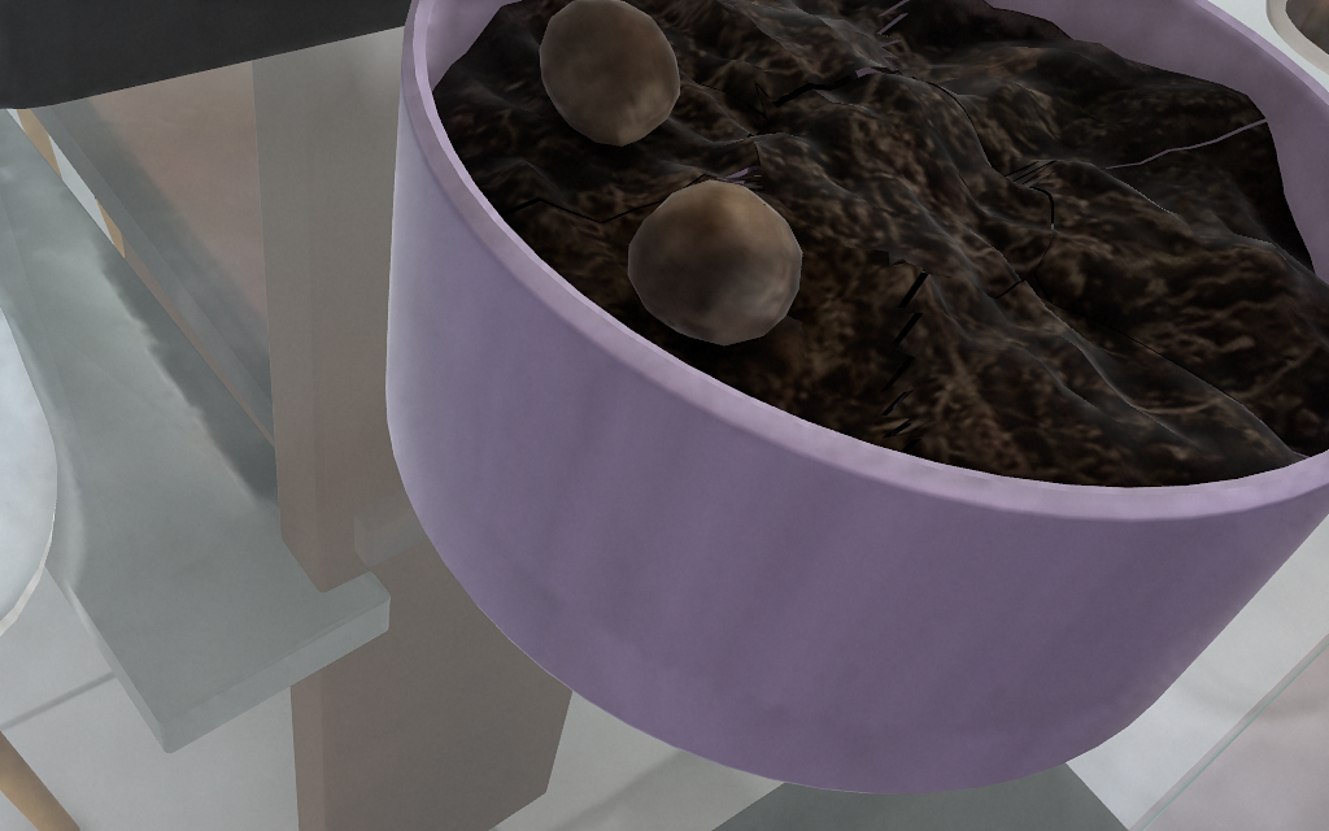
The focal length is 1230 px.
grip width for the clay pebble located at (722,251): 22 mm
the clay pebble located at (722,251) camera range: 150 mm
